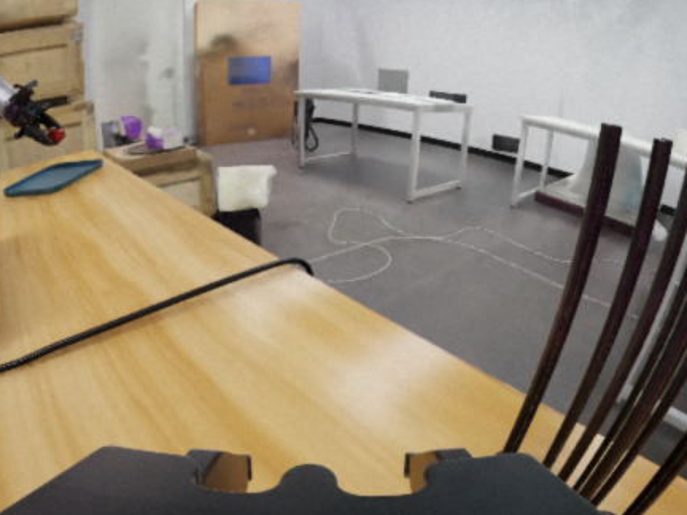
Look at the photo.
further back: the blue tray near (72, 174) or the power cord near (225, 282):
The blue tray.
the spot at pixel (525, 415) to the power cord near (225, 282) dist:
300 mm.
estimated 3D distance, the spot at pixel (250, 259) to the spot at pixel (34, 437):
291 mm.
the blue tray near (72, 174) → the spot at pixel (267, 452) length:
871 mm.
the spot at pixel (393, 310) depth estimate:
1732 mm.
